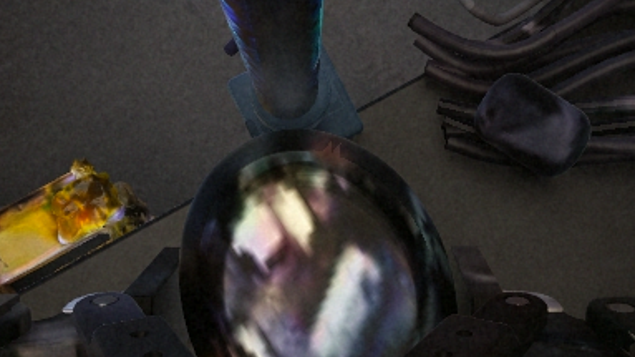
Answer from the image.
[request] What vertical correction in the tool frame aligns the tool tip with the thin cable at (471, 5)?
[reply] Up by 3 inches.
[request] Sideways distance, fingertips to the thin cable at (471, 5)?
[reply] Right by 2 inches.
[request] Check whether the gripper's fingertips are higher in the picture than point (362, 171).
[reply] No.
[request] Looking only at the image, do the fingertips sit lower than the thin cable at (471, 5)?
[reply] Yes.
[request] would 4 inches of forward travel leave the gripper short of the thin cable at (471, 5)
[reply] No.
